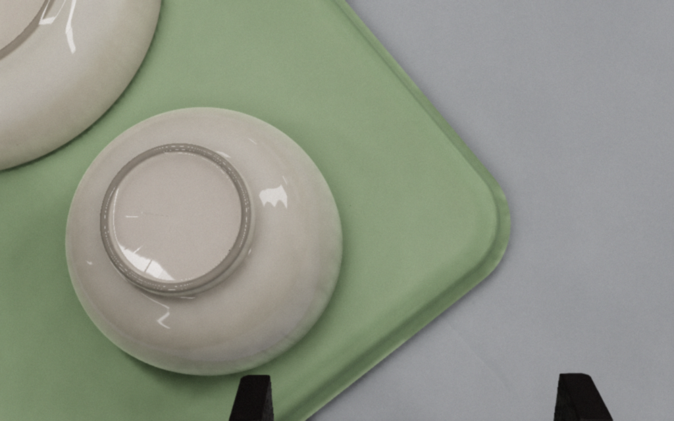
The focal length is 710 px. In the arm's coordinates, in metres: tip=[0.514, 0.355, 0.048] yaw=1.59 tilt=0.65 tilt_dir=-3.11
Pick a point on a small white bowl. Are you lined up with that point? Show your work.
Small white bowl: at (239, 245)
Spot straight below the gripper: (396, 387)
Gap right in the picture ≈ -0.056 m
Gap up in the picture ≈ 0.051 m
Picture right, in the arm's axes = (cos(yaw), sin(yaw)) = (cos(1.59), sin(1.59)) = (-0.019, 1.000)
Picture up, in the arm's axes = (-sin(yaw), cos(yaw)) = (-1.000, -0.019)
Move = gap right * picture right + gap up * picture up = -0.056 * (-0.019, 1.000) + 0.051 * (-1.000, -0.019) = (-0.050, -0.057) m
New position = tip + move = (0.514, 0.355) + (-0.050, -0.057) = (0.464, 0.298) m
Length of the move = sqrt((-0.050)^2 + (-0.057)^2) = 0.076 m
Lined up (within 0.02 m)? 0.076 >= 0.02, so no
